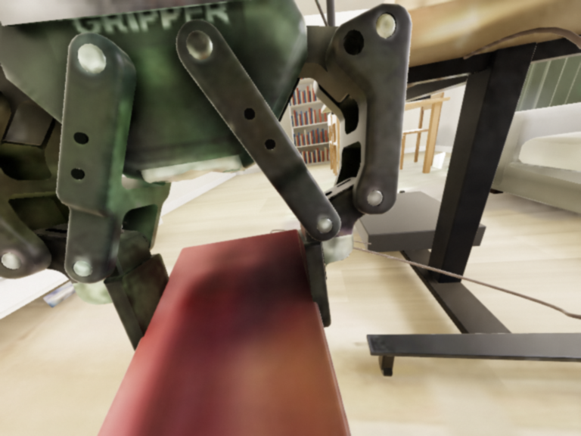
> Estimate how far the point at (70,31) lies from the point at (480,236) in the physical scene. Report lengths in meters. Just the number.
1.067
> Depth estimate for the point at (70,31), please. Report lengths in meters. Just the number.
0.046
> How far back from the lens is the point at (480,236), in meters? Just the number.
0.732
> How far back from the point at (299,262) is the point at (528,28) along the optical axis, in meters? Just the number.
0.198
> Is the point at (244,244) located more distant from the camera compared to the point at (104,129)? True or false?
True
